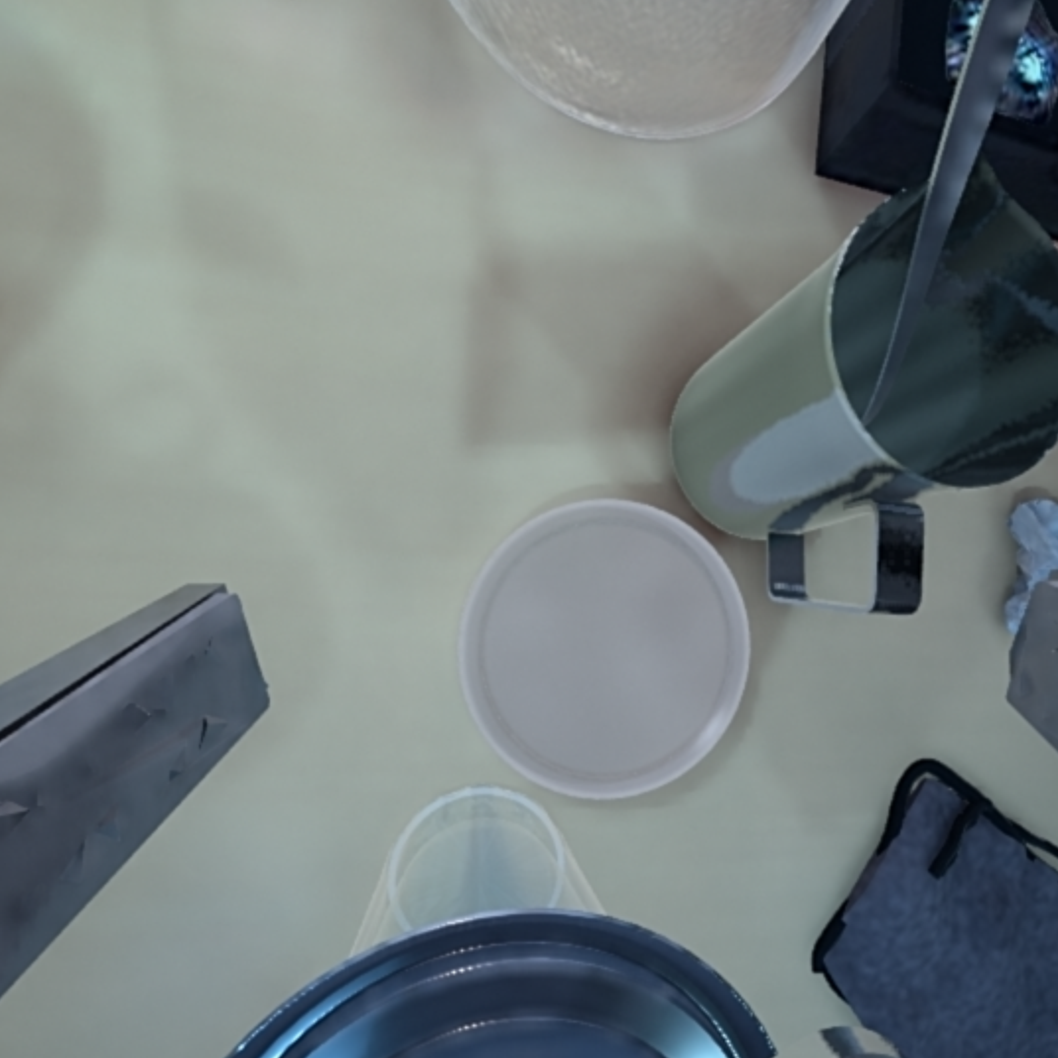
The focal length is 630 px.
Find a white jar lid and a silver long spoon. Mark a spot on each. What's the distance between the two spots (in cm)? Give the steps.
White jar lid: at (586, 607), depth ≈ 20.3 cm
Silver long spoon: at (930, 237), depth ≈ 13.0 cm
Offset across the image ≈ 10.6 cm
Depth offset = 20.3 − 13.0 = 7.3 cm
Straight-line distance = √(offset across the image² + depth offset²) = √(10.6² + 7.3²) = 12.9 cm
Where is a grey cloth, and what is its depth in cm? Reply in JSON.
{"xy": [974, 958], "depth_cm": 24.7}
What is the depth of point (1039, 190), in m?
0.23
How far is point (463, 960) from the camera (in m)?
0.09
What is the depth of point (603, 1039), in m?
0.09
